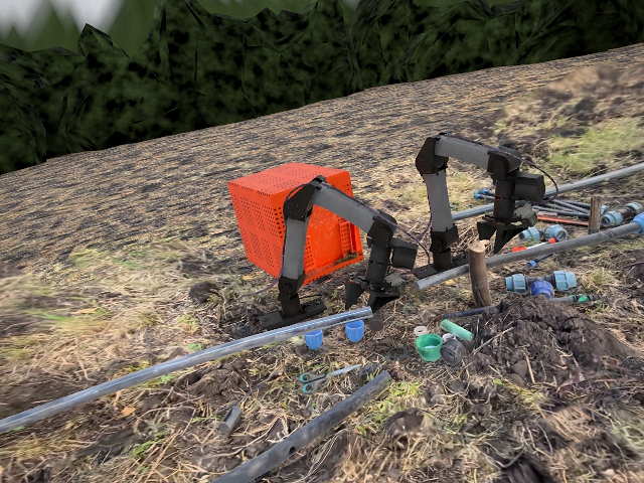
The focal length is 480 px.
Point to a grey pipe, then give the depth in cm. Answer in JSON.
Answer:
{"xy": [288, 333], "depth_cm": 118.1}

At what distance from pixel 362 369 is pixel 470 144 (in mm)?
704

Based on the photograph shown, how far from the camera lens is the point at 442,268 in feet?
5.235

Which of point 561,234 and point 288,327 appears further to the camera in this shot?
point 561,234

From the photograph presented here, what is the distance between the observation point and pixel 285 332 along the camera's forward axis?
1181 mm

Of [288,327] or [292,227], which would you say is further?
[292,227]

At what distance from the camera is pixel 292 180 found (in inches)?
68.20

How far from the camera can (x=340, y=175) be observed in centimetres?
170.0

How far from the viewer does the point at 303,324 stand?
119.2 cm

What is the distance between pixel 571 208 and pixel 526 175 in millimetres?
817

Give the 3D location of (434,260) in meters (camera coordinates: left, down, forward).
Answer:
(-0.380, 0.063, 1.610)

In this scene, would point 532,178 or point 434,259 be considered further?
point 434,259

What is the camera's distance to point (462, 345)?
1.174m

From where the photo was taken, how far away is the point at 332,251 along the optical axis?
69.00 inches

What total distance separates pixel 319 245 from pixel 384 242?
0.478 meters

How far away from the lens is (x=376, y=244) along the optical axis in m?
1.284

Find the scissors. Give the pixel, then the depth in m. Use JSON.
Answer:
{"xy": [314, 382], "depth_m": 1.194}

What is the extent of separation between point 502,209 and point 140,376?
1.045 meters

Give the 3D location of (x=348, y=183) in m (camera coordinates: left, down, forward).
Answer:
(-0.097, -0.210, 1.725)
